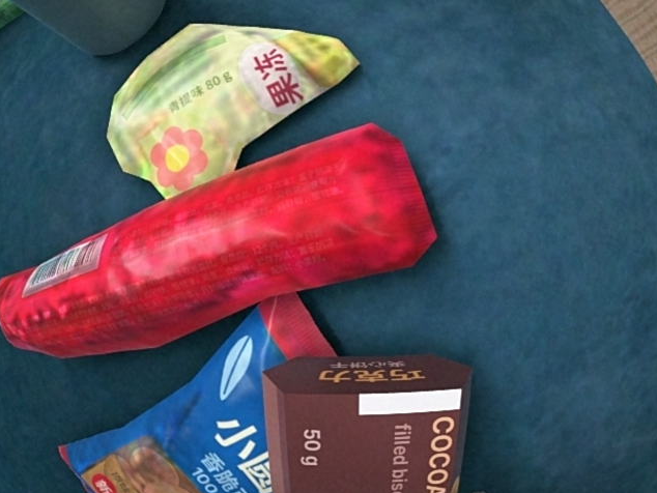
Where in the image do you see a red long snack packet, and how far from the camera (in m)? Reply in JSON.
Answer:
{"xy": [209, 242], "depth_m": 0.122}

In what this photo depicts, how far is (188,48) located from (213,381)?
0.15m

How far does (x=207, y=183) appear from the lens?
13.9 cm

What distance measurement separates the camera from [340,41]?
152 millimetres

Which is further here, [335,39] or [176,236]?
[335,39]

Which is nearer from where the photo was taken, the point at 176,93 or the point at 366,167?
the point at 366,167

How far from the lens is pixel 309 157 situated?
0.420 ft

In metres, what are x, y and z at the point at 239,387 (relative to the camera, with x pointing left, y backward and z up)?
(0.037, -0.141, -0.058)

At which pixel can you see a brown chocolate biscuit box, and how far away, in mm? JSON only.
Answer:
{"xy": [342, 415], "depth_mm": 101}

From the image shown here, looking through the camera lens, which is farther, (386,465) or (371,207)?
(371,207)

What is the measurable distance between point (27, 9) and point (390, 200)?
18.6cm

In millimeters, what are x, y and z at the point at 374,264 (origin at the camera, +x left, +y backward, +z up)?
(-17, -132, -7)

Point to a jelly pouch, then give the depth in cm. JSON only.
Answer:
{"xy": [197, 129], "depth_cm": 14.9}

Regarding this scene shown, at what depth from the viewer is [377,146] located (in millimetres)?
129

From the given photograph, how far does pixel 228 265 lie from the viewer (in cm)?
12.3

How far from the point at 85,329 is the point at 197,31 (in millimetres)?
144

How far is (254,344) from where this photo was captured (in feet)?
0.47

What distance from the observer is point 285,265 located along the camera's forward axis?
12.5cm

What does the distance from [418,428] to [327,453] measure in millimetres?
29

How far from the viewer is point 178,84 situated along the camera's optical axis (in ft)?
0.48
